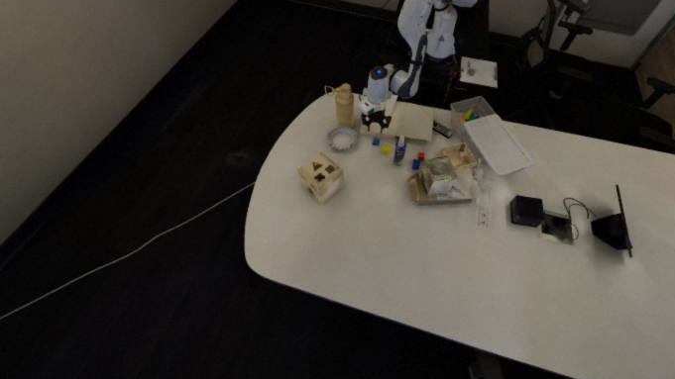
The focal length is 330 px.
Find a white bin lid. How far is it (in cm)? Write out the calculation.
Position in the image: (500, 146)
Edges: (478, 118), (518, 171)
Apparent span = sqrt((518 - 478)^2 + (171 - 118)^2) = 66 px
Actual span ≈ 33.4 cm
Depth = focal length * actual span / apparent span = 330 * 33.4 / 66 = 167.0 cm
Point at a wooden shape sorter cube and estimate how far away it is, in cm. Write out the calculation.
Position in the image: (326, 165)
Edges: (309, 161), (335, 191)
Apparent span = sqrt((335 - 309)^2 + (191 - 161)^2) = 40 px
Actual span ≈ 17.9 cm
Depth = focal length * actual span / apparent span = 330 * 17.9 / 40 = 147.7 cm
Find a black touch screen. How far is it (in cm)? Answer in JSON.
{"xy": [617, 231], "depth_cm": 140.2}
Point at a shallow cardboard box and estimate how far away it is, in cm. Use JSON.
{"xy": [448, 197], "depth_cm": 147.5}
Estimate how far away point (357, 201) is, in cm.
149.0
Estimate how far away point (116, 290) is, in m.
1.909
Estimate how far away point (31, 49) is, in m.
1.824
